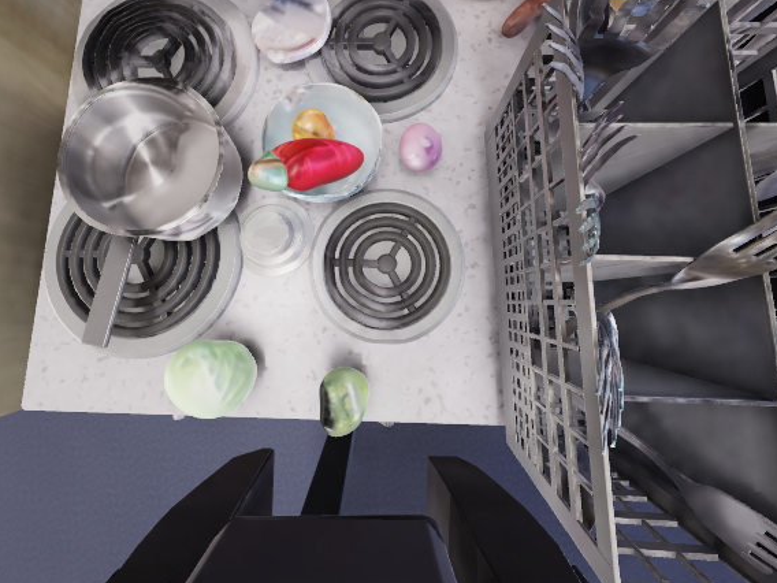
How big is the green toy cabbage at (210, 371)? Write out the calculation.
Physical size ~ 4.7 cm
Edges: (210, 341), (210, 418)
Apparent size = 418 - 341 = 77 px
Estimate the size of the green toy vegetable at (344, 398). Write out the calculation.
Physical size ~ 4.4 cm
Edges: (344, 366), (344, 434)
Apparent size = 434 - 366 = 68 px
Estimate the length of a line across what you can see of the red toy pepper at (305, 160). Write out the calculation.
Physical size ~ 3.5 cm
Edges: (305, 138), (305, 191)
Apparent size = 191 - 138 = 53 px
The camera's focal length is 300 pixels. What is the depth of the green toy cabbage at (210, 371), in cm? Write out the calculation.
Depth = focal length * physical size / apparent size = 300 * 4.7 / 77 = 18.3 cm
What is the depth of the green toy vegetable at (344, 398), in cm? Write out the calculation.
Depth = focal length * physical size / apparent size = 300 * 4.4 / 68 = 19.4 cm
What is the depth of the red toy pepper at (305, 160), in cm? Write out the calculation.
Depth = focal length * physical size / apparent size = 300 * 3.5 / 53 = 19.8 cm
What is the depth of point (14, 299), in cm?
23.1
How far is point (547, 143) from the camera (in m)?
0.152
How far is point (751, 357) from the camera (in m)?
0.124
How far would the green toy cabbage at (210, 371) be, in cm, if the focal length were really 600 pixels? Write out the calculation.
Depth = focal length * physical size / apparent size = 600 * 4.7 / 77 = 36.6 cm
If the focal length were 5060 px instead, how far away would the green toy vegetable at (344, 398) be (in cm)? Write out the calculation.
Depth = focal length * physical size / apparent size = 5060 * 4.4 / 68 = 327.4 cm
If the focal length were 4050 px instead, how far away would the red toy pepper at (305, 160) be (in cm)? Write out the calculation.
Depth = focal length * physical size / apparent size = 4050 * 3.5 / 53 = 267.5 cm
